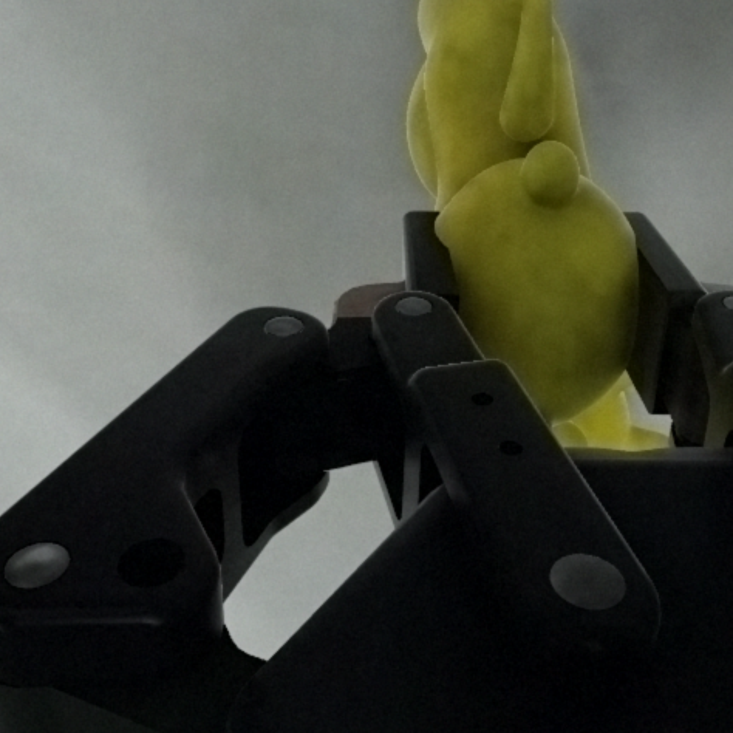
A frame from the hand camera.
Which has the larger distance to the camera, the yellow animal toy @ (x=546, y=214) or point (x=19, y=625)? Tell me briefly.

That's the yellow animal toy @ (x=546, y=214).

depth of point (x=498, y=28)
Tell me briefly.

The camera is 15.3 centimetres from point (x=498, y=28).

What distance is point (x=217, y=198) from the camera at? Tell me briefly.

It's roughly 25.1 centimetres from the lens.

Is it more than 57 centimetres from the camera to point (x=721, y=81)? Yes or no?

no

